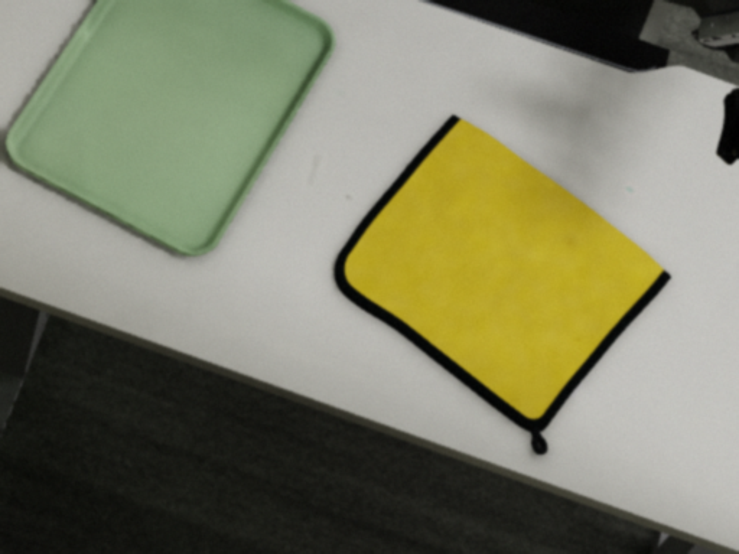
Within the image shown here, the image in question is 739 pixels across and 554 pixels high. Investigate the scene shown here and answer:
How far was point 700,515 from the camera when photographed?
2713 mm

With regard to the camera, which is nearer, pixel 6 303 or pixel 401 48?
pixel 401 48

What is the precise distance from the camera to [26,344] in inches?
130.29

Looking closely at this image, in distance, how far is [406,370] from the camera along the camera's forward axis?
2715mm

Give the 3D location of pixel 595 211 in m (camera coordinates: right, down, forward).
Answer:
(0.260, -0.076, 2.868)

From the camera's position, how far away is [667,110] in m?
2.96

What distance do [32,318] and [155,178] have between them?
0.55m

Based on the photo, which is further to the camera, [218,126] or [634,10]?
[634,10]

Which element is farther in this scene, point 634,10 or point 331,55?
point 634,10

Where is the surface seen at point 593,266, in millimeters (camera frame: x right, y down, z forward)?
(254, -12, 2823)

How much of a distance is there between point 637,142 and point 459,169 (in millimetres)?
230

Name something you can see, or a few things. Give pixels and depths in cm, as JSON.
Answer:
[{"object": "green tray", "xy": [159, 111], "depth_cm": 279.5}, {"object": "yellow towel", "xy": [514, 271], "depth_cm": 279.6}]

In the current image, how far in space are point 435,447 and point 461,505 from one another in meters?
0.82

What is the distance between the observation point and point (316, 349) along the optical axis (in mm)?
2702

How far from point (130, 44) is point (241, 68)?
0.424 ft

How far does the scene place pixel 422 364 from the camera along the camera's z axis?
2.72m

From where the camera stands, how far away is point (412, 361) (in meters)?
2.72

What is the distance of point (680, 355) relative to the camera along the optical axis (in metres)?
2.80
